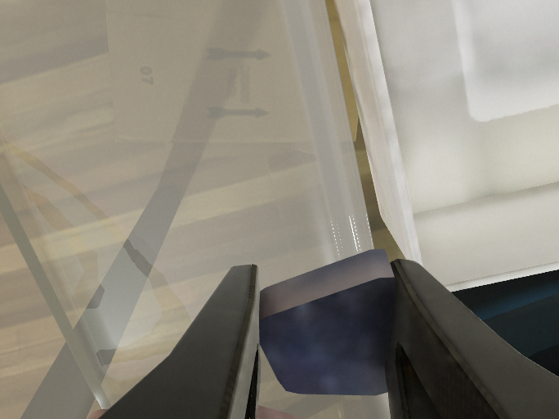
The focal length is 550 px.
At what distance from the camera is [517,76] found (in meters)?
0.195

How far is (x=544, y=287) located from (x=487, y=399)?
17.1 cm

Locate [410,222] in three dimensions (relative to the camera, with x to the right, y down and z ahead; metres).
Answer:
(0.040, 0.004, 0.165)

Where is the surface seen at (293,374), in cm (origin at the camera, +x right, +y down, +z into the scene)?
(0.3, 3.1, 10.1)

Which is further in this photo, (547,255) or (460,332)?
(547,255)

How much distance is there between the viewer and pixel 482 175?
20.8cm

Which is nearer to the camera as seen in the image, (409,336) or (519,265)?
(409,336)

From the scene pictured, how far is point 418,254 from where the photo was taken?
0.169 m

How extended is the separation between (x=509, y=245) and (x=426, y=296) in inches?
4.60

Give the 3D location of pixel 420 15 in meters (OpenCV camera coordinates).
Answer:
(0.048, -0.066, 0.187)

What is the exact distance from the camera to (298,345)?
0.098 meters

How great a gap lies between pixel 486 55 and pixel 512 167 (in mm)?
43

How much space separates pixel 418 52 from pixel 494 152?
0.048m

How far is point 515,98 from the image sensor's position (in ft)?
0.649

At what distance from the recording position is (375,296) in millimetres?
93

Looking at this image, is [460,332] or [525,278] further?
[525,278]

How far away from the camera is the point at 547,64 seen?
19.4 centimetres

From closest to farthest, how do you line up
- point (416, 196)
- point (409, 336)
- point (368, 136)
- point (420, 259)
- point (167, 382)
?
point (167, 382) → point (409, 336) → point (420, 259) → point (368, 136) → point (416, 196)

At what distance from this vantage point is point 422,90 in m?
0.196

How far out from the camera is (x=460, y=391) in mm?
61

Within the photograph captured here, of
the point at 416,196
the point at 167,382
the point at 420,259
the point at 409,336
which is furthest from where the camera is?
the point at 416,196

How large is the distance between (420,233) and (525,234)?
0.118 feet

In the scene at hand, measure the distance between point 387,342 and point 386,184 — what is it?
0.092 metres
